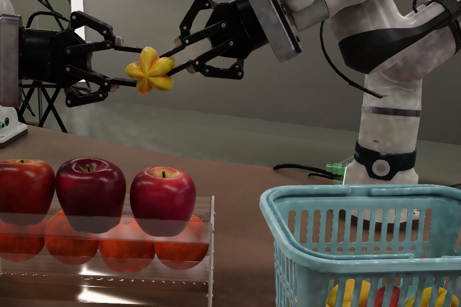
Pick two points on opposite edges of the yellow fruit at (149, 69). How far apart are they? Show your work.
True size ≈ 6.7 cm
Endpoints: (148, 93), (151, 47)
Size in the image = sqrt((151 - 148)^2 + (93 - 47)^2) = 46 px
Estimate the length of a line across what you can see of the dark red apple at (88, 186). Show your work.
True size ≈ 8.0 cm
Endpoints: (55, 185), (126, 188)
Size in the image = sqrt((126 - 55)^2 + (188 - 185)^2) = 71 px
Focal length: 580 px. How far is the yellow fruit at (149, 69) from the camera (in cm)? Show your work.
Depth = focal length * true size / size in the image = 580 * 6.7 / 46 = 84.5 cm
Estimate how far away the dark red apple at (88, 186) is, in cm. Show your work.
Depth = focal length * true size / size in the image = 580 * 8.0 / 71 = 65.4 cm
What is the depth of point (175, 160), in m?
1.52
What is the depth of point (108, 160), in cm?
150.0
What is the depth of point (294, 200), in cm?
85.2
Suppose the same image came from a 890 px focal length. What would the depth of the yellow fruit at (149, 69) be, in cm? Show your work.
Depth = focal length * true size / size in the image = 890 * 6.7 / 46 = 129.6 cm
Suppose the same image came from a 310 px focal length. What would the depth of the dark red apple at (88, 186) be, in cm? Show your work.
Depth = focal length * true size / size in the image = 310 * 8.0 / 71 = 34.9 cm
